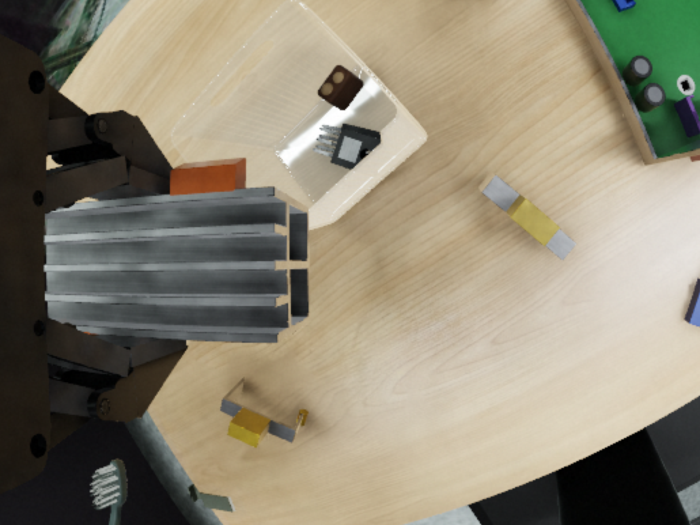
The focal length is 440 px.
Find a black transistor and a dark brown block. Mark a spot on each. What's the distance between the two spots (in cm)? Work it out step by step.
Black transistor: at (354, 140), depth ~ 29.8 cm
Dark brown block: at (339, 95), depth ~ 29.3 cm
Offset across the image ~ 3.3 cm
Depth offset = 29.8 - 29.3 = 0.5 cm
Straight-line distance = sqrt(offset across the image**2 + depth offset**2) = sqrt(3.3**2 + 0.5**2) = 3.3 cm
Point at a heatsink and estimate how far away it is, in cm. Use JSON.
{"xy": [182, 289], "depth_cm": 14.9}
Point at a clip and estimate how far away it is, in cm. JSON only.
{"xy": [556, 242], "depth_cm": 25.6}
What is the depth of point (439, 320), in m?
0.322
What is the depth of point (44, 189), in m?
0.069
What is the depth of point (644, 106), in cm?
23.1
